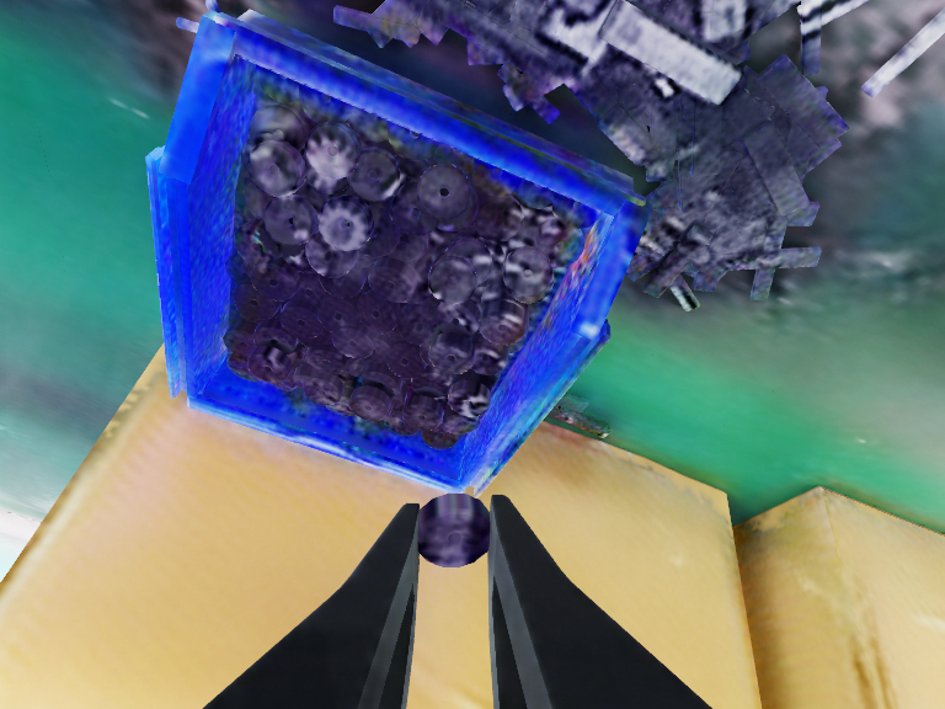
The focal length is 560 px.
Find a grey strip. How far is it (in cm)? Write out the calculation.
Pixel: (685, 70)
Endpoints: (608, 16), (733, 88)
Span in pixels = √((733 − 608)² + (88 − 16)²) = 144 px
Physical span ≈ 3.9 cm
Depth = focal length × physical span ÷ span in pixels = 560 × 3.9 ÷ 144 = 15.2 cm
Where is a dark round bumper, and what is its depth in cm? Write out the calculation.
Pixel: (465, 537)
Endpoints: (454, 493), (454, 567)
Span in pixels = 567 − 493 = 74 px
Physical span ≈ 1.5 cm
Depth = focal length × physical span ÷ span in pixels = 560 × 1.5 ÷ 74 = 11.4 cm
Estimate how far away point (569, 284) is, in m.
0.17
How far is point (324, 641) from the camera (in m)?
0.06
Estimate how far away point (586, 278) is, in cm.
16.0
